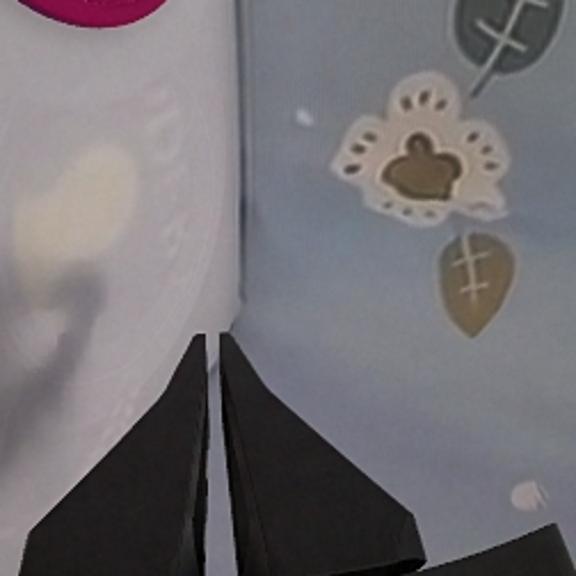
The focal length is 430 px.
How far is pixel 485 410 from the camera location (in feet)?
0.82

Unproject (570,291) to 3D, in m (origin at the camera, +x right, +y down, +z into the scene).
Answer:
(0.162, 0.004, 0.208)

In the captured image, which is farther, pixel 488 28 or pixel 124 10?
pixel 488 28

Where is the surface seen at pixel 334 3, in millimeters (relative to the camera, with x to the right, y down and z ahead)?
(28, -127, 163)

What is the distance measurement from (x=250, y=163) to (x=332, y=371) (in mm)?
138

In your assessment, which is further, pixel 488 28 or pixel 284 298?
pixel 284 298

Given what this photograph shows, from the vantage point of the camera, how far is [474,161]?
18.7 cm

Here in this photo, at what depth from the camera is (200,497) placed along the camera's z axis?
0.295 feet

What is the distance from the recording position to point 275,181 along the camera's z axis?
228mm

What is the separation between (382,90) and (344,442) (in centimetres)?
18.4

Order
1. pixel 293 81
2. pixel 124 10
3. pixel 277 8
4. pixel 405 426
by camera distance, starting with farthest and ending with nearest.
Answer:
pixel 405 426, pixel 293 81, pixel 277 8, pixel 124 10

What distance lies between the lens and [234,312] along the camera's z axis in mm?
287

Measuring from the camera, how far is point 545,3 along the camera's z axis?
5.23 inches

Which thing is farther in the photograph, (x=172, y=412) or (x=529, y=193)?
(x=529, y=193)

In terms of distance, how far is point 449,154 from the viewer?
0.19m

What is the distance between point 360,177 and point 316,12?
84mm

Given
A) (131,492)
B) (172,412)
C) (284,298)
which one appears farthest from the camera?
(284,298)

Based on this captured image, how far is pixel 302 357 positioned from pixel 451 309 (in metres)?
0.10

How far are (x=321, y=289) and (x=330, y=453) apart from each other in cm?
20.4

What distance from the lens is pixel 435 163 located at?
19.5 centimetres

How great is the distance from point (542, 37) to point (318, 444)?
7.36 inches

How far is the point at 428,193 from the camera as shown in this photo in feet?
0.67

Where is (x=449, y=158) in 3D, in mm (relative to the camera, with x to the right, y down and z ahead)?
(80, -60, 191)
